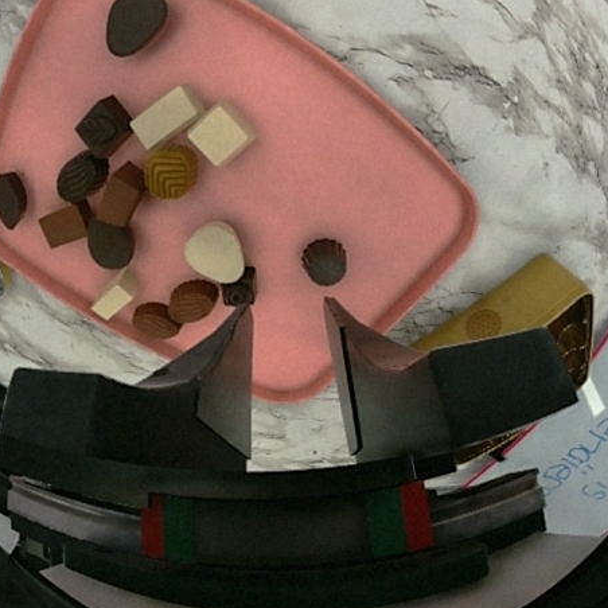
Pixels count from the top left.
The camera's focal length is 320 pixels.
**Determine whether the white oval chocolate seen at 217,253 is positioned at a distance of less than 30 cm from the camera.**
yep

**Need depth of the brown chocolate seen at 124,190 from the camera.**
13.6 cm

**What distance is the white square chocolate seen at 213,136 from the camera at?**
13.5 cm

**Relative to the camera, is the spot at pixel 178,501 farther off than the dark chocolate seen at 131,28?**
nope

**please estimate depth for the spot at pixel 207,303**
19.3 cm

